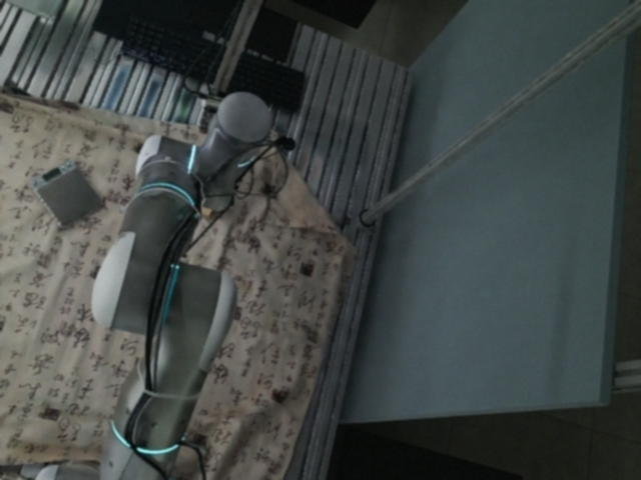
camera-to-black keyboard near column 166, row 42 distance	166 cm
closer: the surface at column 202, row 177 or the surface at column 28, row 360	the surface at column 202, row 177
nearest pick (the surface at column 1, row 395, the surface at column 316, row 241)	the surface at column 1, row 395
